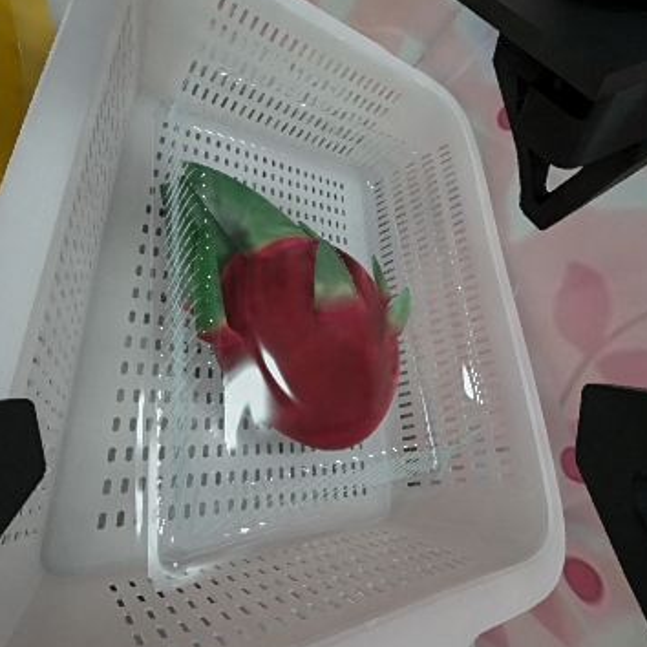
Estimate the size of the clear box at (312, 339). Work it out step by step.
Physical span ≈ 21.8 cm
Endpoints: (308, 542), (318, 108)
Span in pixels = √((318 − 308)² + (542 − 108)²) = 434 px
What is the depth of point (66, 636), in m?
0.130
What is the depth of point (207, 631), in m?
0.136
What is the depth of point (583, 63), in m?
0.086
